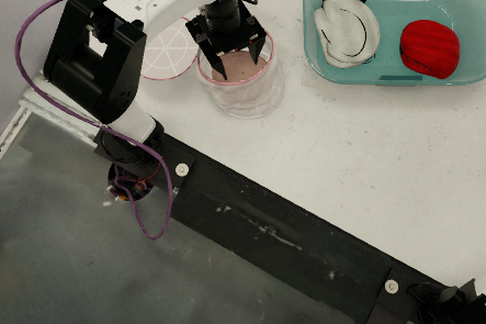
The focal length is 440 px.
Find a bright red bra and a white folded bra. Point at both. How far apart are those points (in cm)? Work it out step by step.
Bright red bra: at (421, 41), depth ≈ 87.4 cm
White folded bra: at (354, 30), depth ≈ 88.0 cm
Offset across the image ≈ 13.4 cm
Depth offset = 88.0 - 87.4 = 0.6 cm
Distance = √(offset across the image² + depth offset²) = √(13.4² + 0.6²) = 13.4 cm
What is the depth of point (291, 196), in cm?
85.5
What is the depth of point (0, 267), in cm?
85.0
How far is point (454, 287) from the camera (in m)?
0.689
